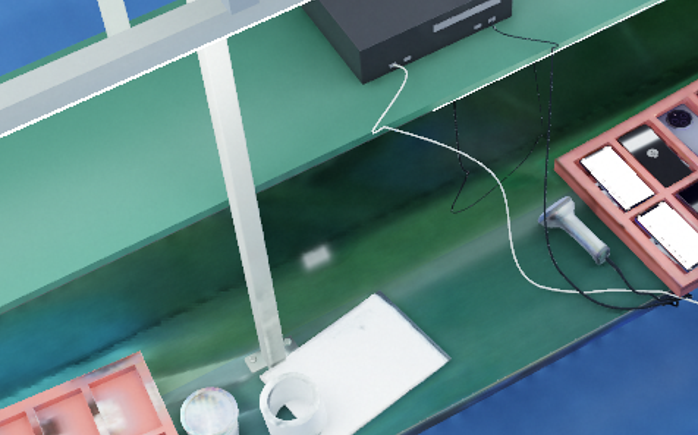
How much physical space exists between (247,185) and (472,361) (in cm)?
67.2

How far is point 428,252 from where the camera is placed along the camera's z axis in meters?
2.959

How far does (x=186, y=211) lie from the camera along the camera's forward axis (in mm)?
2475

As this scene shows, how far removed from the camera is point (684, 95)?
10.236 ft

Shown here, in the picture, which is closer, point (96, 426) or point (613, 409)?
point (96, 426)

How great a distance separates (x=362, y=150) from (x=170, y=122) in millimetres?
638

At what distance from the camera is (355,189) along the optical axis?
10.072ft

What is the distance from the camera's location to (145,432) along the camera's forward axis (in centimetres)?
268.2

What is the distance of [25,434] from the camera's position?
2.696 metres

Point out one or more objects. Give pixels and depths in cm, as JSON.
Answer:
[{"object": "white tub", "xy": [214, 421], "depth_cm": 264.7}, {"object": "red compartment tray", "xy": [584, 183], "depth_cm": 299.0}]

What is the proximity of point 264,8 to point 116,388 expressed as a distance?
3.622ft

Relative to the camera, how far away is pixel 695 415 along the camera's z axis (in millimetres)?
3548

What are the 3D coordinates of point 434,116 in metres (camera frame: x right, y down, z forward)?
(0.187, -0.221, 3.179)

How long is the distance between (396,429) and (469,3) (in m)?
0.798

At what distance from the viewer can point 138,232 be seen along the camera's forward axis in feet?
8.055

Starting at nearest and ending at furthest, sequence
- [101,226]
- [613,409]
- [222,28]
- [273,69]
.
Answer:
1. [222,28]
2. [101,226]
3. [273,69]
4. [613,409]

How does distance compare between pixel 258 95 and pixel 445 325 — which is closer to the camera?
pixel 258 95

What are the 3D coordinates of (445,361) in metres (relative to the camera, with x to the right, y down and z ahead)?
(0.184, 0.276, 2.795)
